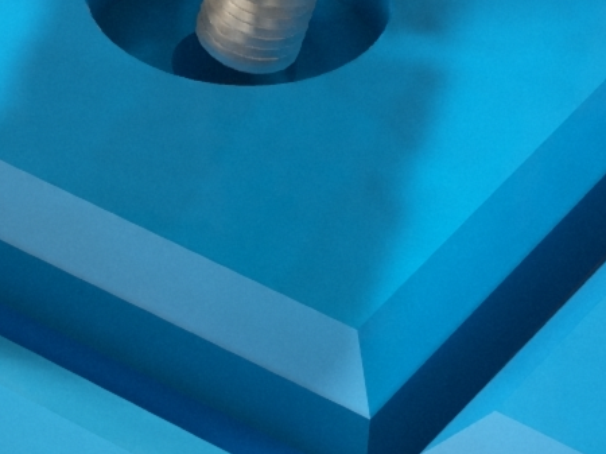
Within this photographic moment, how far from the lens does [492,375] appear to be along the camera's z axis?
55.5 centimetres

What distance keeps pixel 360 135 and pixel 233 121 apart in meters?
0.02

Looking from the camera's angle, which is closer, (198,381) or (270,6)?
(198,381)

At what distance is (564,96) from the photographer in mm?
564

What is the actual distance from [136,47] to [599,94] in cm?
7.2

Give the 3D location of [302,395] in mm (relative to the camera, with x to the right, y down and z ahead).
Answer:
(0, 22, 525)

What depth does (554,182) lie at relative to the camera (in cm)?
55.5

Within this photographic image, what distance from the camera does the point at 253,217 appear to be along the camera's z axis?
53.9 cm

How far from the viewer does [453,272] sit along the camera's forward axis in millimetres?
537

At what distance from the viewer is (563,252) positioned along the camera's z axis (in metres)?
0.56

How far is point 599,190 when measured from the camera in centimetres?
56.3

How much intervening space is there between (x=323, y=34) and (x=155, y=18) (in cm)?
2.6

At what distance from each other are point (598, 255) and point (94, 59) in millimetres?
79

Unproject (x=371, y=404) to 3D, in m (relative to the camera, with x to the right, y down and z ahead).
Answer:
(0.009, 0.024, 0.521)

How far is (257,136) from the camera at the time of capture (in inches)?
21.76

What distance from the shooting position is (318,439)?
0.53 metres

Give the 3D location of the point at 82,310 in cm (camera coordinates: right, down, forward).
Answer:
(-3.0, 1.2, 54.2)

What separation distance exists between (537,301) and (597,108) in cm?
2.9

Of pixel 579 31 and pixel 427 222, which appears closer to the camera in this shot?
pixel 427 222
